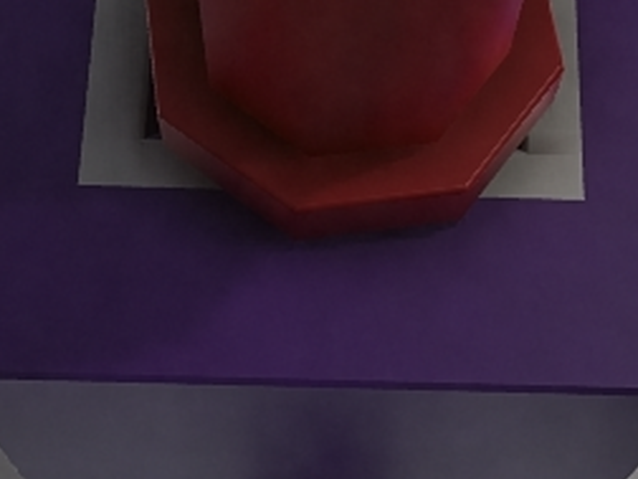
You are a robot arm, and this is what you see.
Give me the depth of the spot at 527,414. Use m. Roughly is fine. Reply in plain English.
That's 0.07 meters.
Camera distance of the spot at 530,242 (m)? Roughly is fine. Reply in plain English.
It's roughly 0.07 meters from the lens.
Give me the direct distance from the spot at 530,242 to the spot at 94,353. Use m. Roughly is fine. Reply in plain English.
About 0.02 meters, straight-line.
